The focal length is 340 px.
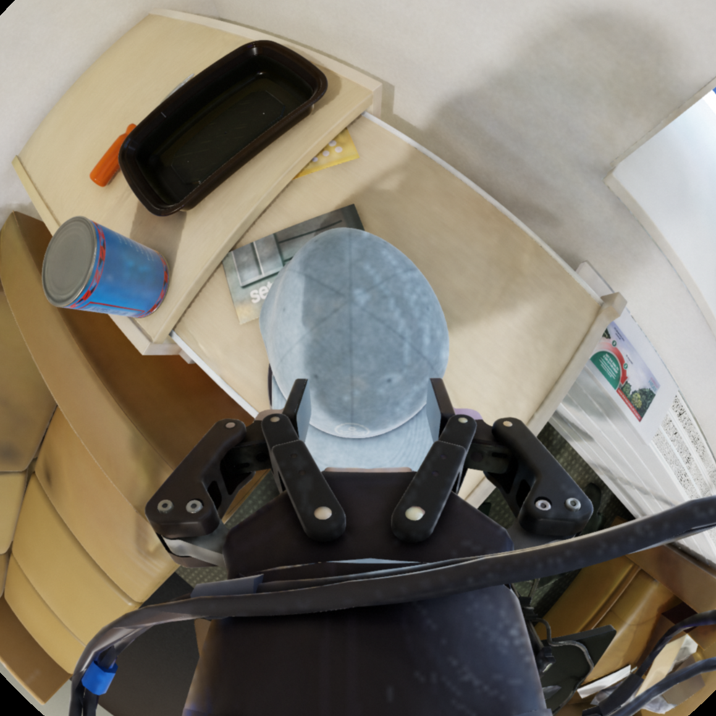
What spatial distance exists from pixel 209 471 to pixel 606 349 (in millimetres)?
522

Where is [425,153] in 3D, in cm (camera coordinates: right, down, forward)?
(7.6, -23.1, 32.9)

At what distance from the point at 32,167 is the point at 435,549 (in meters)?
0.713

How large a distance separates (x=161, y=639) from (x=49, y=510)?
1064mm

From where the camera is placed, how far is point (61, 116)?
1.013 ft

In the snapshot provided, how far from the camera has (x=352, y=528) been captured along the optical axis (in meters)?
0.087

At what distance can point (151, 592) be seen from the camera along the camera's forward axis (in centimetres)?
62.7

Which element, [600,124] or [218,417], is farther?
[218,417]

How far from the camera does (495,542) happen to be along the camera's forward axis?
0.079m

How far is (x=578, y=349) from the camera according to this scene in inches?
12.70

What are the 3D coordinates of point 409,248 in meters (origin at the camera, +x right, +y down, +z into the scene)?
(0.052, -0.112, 0.332)

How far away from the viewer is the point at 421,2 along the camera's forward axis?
216 millimetres

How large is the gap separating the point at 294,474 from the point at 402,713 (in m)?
0.078

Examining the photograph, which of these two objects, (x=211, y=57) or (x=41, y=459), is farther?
(x=41, y=459)

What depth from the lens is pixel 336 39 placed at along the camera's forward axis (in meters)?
0.352

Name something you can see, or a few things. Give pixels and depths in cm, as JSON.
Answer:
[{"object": "blue can", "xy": [126, 272], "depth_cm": 23.4}, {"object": "black plastic tray", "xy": [155, 165], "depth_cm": 30.2}]

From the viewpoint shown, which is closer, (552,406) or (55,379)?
(552,406)

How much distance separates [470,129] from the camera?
0.373 metres
